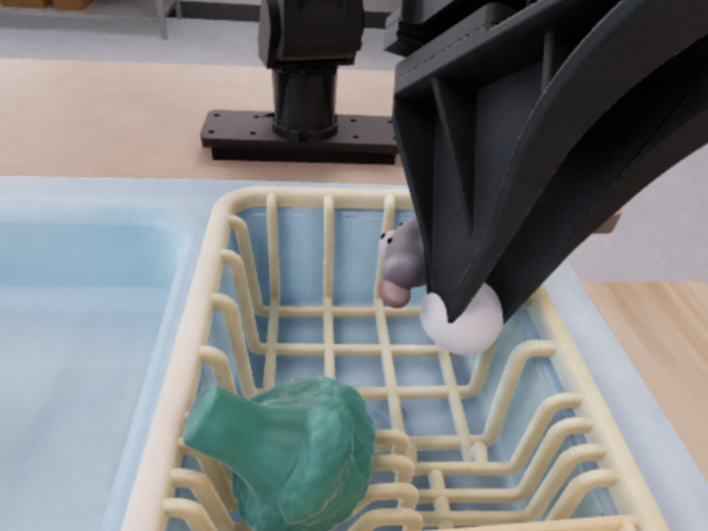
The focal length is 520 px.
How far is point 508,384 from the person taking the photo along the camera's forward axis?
180mm

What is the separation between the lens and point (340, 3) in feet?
1.391

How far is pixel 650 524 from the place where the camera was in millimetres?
123

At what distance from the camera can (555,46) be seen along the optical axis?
0.400 feet

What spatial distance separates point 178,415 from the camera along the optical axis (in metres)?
0.140

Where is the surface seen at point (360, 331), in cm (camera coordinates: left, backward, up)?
(-0.3, -25.7, -3.3)

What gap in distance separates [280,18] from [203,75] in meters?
0.307

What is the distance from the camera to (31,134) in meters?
0.526

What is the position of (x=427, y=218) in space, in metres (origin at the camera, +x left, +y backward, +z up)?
(-0.025, -0.178, 0.016)

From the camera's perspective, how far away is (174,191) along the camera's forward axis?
24.5 cm

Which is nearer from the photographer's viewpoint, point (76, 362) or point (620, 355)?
point (620, 355)

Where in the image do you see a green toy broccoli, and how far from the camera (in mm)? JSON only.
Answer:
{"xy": [294, 444], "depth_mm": 131}

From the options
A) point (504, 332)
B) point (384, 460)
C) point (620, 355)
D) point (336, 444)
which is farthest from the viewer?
point (504, 332)

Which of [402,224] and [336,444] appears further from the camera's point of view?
[402,224]

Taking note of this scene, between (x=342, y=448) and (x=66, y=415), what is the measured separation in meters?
0.141

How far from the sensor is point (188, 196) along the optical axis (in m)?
0.243

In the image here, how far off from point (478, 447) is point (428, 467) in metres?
0.021

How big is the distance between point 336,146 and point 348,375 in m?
0.317
